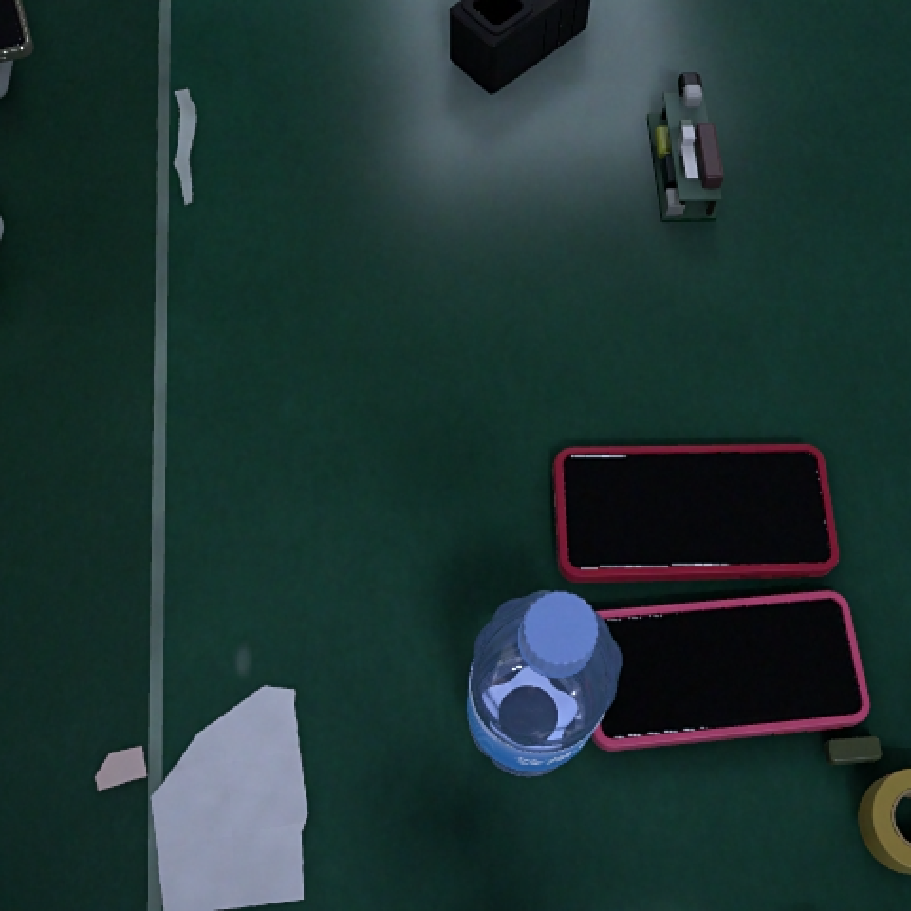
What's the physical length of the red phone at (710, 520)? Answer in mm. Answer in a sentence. The estimated length of the red phone at (710, 520) is 167 millimetres.
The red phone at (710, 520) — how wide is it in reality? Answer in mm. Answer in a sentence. In reality, the red phone at (710, 520) is 84 millimetres wide.
